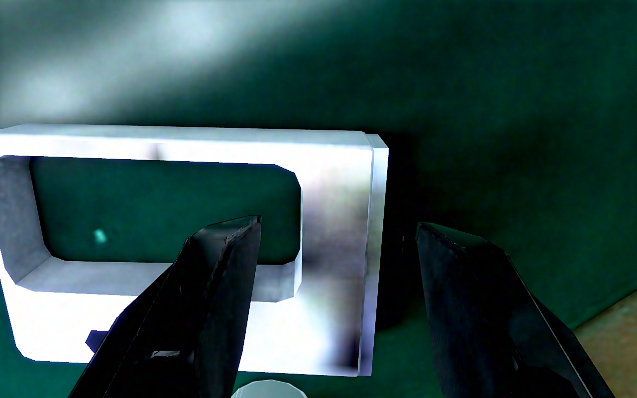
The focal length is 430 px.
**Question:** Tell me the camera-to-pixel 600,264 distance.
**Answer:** ~5.2 inches

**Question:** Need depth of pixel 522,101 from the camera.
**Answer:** ~4.6 inches

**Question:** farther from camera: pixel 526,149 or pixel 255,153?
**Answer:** pixel 526,149

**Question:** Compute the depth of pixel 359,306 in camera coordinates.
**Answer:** ~4.4 inches

